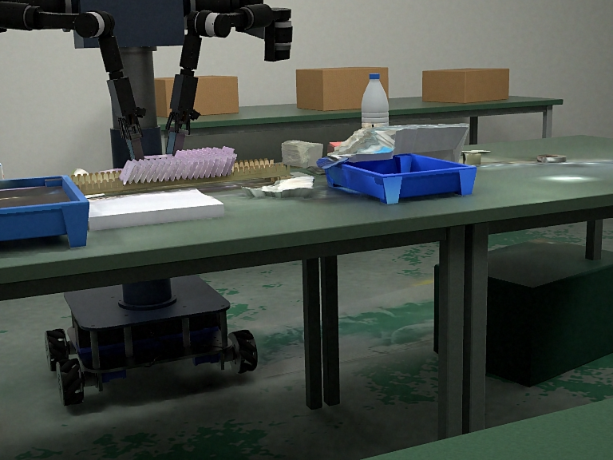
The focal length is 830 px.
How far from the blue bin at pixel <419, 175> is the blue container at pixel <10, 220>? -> 0.8 meters.
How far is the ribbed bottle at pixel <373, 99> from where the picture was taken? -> 2.4 meters.
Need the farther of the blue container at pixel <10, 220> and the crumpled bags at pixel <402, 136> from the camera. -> The crumpled bags.
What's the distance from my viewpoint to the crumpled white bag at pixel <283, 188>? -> 1.9 meters.
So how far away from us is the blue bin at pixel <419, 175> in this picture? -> 1.8 meters.
